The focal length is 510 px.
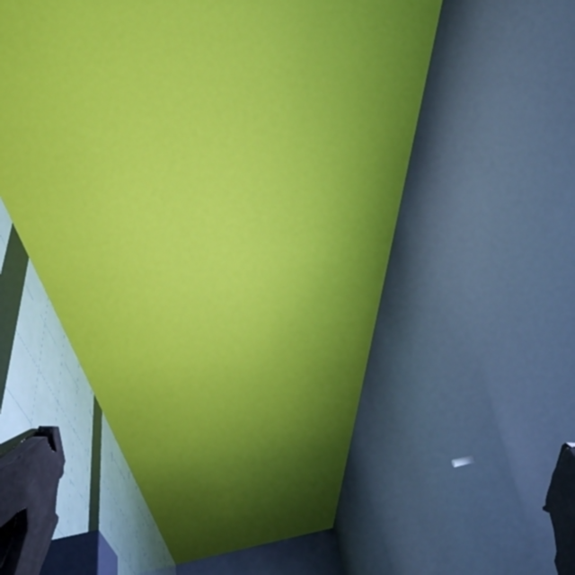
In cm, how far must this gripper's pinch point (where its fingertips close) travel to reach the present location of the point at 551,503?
4.5

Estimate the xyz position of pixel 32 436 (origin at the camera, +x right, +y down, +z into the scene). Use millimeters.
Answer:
(-45, 26, 91)

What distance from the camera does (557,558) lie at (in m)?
0.089

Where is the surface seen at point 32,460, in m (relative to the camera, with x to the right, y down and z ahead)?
(-0.043, 0.029, 0.086)

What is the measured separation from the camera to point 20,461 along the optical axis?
8.2 cm

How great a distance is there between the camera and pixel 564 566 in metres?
0.087

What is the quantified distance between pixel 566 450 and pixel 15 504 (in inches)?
3.58

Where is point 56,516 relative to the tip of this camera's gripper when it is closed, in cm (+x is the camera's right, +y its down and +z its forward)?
(-4.5, 1.0, 0.0)

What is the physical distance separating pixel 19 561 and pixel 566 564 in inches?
3.56

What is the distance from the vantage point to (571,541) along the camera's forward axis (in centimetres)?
8.5

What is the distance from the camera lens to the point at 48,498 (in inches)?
3.62

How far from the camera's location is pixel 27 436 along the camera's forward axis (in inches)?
3.54

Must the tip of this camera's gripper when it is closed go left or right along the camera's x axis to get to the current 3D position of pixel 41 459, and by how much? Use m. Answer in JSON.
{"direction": "left", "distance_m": 0.045}

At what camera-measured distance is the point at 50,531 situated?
0.093m

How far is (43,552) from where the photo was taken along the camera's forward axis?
0.091 m

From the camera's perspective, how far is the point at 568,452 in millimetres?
86

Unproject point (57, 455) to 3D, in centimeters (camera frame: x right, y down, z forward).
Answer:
(-4.3, 3.1, 9.5)
